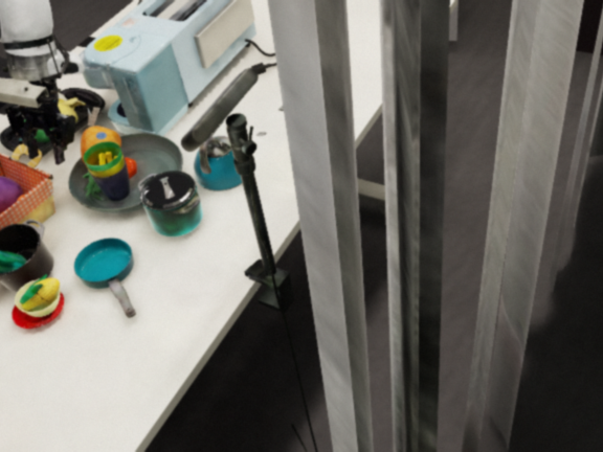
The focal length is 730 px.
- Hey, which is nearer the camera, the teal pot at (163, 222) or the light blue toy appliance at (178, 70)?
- the teal pot
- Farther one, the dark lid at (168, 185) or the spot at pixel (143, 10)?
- the spot at pixel (143, 10)
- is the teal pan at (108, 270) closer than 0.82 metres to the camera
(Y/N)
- N
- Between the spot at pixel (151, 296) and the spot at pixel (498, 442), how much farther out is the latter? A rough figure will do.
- about 0.5 metres
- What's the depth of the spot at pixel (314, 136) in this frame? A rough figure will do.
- about 0.4 metres
